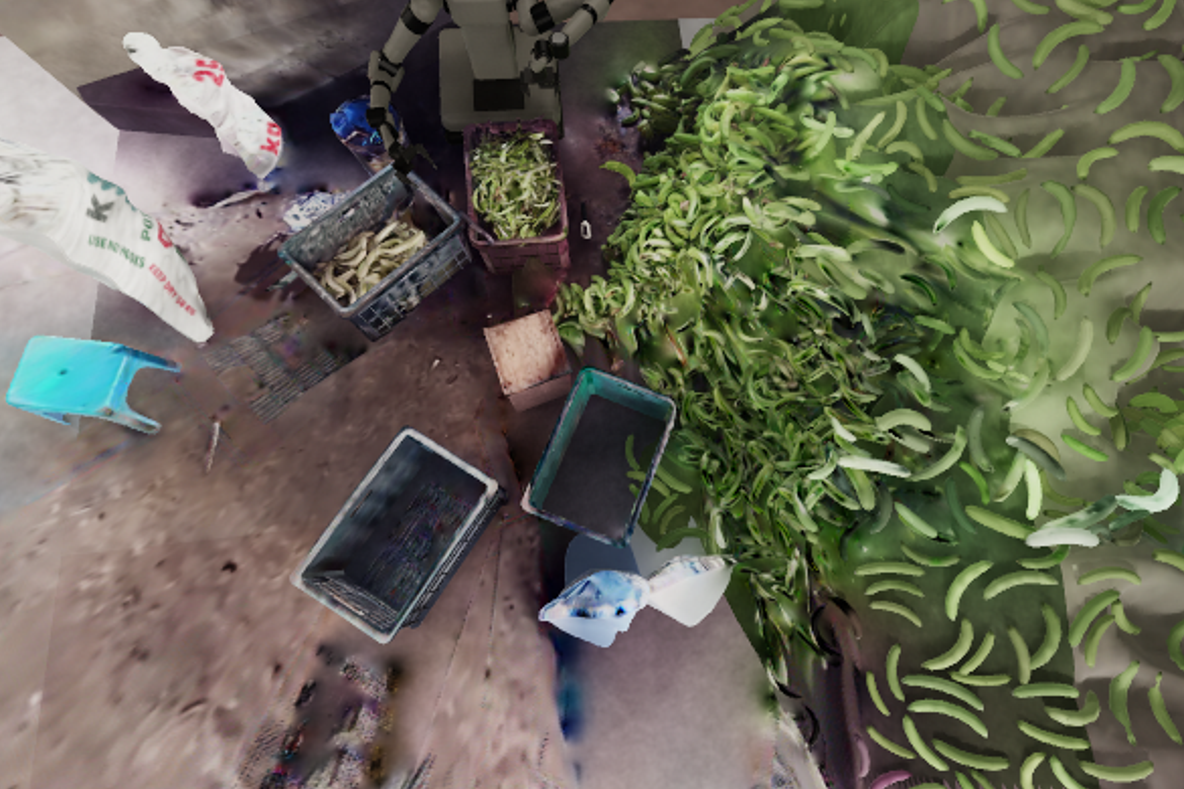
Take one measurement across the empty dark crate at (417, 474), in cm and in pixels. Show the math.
True size ≈ 45.9 cm
Edge pixels: (346, 499), (455, 574)
Size in the image = √((455 - 346)² + (574 - 499)²) = 132 px
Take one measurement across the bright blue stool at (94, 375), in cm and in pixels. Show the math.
True size ≈ 25.4 cm
Edge pixels: (90, 416), (98, 342)
Size in the image = √((98 - 90)² + (416 - 342)²) = 74 px
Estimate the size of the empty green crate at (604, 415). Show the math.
True size ≈ 52.5 cm
Edge pixels: (572, 529), (631, 382)
Size in the image = √((631 - 572)² + (529 - 382)²) = 158 px
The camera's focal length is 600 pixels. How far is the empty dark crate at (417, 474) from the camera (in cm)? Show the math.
Distance from the camera = focal length × true size / size in the image = 600 × 45.9 / 132 = 208.6 cm
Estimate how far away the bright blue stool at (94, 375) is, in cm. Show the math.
Distance from the camera = focal length × true size / size in the image = 600 × 25.4 / 74 = 205.9 cm
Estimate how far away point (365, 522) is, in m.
2.018
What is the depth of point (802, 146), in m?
1.988
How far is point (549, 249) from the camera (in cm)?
228.5
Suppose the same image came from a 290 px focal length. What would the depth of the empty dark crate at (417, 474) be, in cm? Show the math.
Distance from the camera = focal length × true size / size in the image = 290 × 45.9 / 132 = 100.8 cm
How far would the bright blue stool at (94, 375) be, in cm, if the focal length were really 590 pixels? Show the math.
Distance from the camera = focal length × true size / size in the image = 590 × 25.4 / 74 = 202.5 cm
